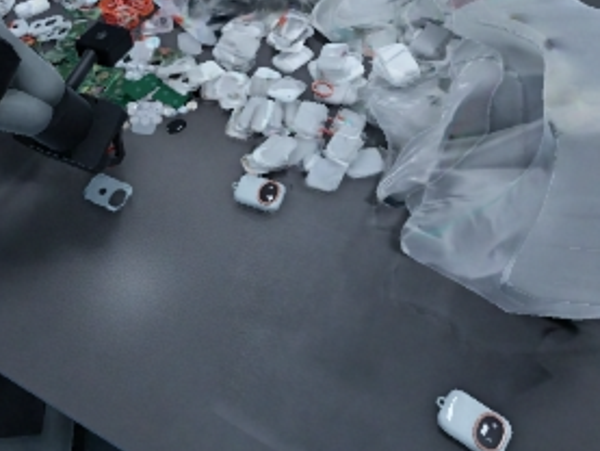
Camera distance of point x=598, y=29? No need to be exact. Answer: 54cm
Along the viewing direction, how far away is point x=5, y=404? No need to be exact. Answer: 100cm
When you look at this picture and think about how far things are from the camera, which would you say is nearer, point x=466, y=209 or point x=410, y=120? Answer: point x=466, y=209
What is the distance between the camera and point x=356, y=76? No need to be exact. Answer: 67cm
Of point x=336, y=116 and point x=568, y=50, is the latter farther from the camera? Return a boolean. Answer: false
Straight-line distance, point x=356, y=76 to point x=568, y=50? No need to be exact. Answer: 25cm
